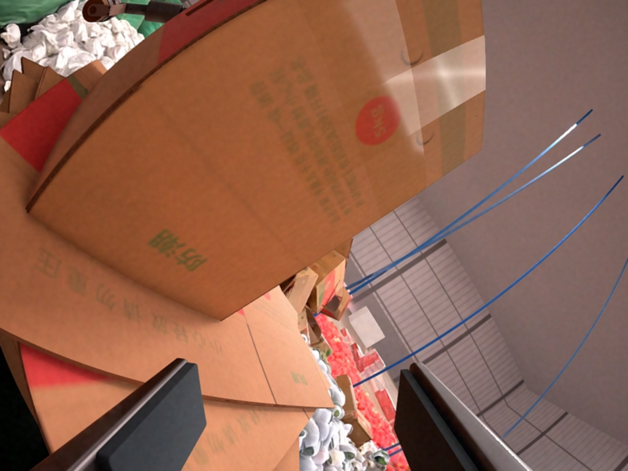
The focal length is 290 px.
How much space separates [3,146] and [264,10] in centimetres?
16.9

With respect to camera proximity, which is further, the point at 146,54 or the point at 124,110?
the point at 146,54

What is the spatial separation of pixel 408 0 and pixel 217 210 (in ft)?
0.542

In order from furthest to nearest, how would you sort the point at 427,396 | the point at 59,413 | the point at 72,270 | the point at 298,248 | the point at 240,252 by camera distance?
the point at 298,248, the point at 240,252, the point at 72,270, the point at 59,413, the point at 427,396

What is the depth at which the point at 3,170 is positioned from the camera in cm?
9.3

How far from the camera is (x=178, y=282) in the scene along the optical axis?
195 mm

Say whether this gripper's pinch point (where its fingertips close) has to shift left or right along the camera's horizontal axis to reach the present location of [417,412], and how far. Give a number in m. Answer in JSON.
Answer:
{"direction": "right", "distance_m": 0.027}

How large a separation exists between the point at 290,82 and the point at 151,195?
0.094m

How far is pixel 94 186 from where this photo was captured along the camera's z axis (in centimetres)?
11.9

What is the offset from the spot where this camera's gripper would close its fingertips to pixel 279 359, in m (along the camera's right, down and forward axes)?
(-0.037, 0.105, 0.260)

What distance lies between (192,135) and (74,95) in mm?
206

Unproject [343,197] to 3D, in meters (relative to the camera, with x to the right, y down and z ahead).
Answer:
(0.021, -0.027, 0.210)

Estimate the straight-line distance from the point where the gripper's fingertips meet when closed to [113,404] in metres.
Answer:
0.115

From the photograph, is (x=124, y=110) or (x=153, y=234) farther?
(x=153, y=234)

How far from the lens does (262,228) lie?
19.6 centimetres

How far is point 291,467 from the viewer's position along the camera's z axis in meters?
0.220

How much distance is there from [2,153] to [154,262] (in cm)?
12.8

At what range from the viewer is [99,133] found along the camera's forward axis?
10.4 cm

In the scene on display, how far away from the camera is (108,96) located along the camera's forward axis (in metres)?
0.118

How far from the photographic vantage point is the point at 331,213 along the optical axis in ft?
0.710

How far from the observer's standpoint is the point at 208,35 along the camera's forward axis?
0.325 feet

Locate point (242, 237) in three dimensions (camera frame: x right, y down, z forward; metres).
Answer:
(-0.048, 0.001, 0.193)

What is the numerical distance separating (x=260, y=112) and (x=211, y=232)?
0.082m

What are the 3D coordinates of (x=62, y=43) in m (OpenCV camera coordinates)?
(-1.316, -1.008, 0.877)

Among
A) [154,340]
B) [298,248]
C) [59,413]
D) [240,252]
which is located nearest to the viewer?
[59,413]

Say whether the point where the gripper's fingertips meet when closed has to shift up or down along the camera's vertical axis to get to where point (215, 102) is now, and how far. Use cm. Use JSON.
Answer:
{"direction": "up", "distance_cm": 10.8}

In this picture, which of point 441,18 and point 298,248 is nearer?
point 441,18
